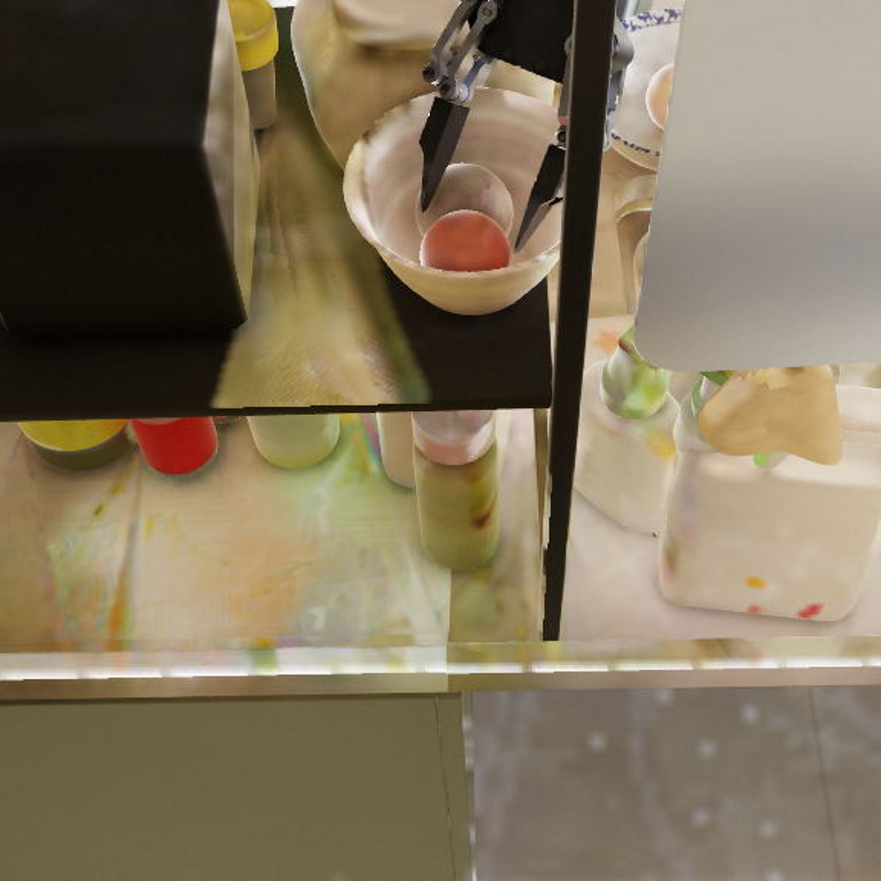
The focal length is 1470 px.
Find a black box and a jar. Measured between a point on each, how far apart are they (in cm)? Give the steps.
Black box: at (144, 130), depth ≈ 71.3 cm
Jar: at (471, 482), depth ≈ 97.7 cm
Offset across the image ≈ 24.7 cm
Depth offset = 97.7 − 71.3 = 26.4 cm
Distance = √(offset across the image² + depth offset²) = √(24.7² + 26.4²) = 36.2 cm
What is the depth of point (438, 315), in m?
0.830
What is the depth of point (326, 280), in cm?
84.9
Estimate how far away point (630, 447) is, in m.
1.012
